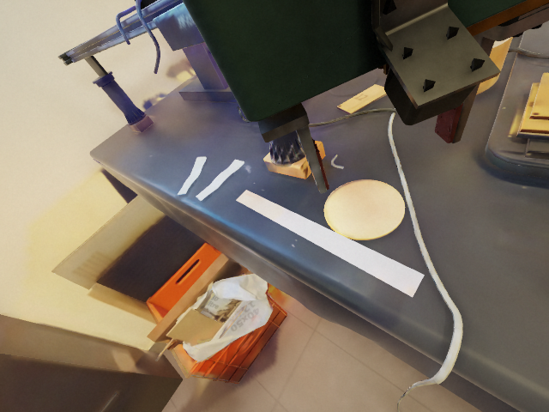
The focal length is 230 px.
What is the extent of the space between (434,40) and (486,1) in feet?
0.108

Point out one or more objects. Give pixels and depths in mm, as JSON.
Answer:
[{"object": "white strip", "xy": [407, 277], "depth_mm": 170}, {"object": "white plastic bag", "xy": [189, 332], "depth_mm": 610}, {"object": "white cable", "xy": [447, 365], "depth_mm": 131}, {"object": "wooden cylinder", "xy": [359, 221], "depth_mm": 211}, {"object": "wooden tag", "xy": [370, 92], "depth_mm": 343}]

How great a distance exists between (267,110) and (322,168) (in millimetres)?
66

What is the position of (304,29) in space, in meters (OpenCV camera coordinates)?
(0.012, -0.067, 0.087)

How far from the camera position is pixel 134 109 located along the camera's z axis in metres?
0.578

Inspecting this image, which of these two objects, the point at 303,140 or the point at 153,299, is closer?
the point at 303,140

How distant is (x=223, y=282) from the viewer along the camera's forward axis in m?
0.686

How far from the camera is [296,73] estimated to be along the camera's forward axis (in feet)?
0.323

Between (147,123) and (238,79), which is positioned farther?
(147,123)

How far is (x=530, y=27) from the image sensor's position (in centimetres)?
10.3

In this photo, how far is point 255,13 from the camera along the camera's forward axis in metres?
0.081

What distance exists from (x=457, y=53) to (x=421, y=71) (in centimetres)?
1.3

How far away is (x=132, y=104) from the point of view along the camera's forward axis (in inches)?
22.62

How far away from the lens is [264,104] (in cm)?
10.6

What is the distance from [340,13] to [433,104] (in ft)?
0.159

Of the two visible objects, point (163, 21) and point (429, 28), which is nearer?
point (429, 28)

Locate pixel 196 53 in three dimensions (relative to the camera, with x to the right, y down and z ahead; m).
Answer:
(-0.163, -0.315, 0.475)

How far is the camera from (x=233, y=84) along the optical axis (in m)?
0.099
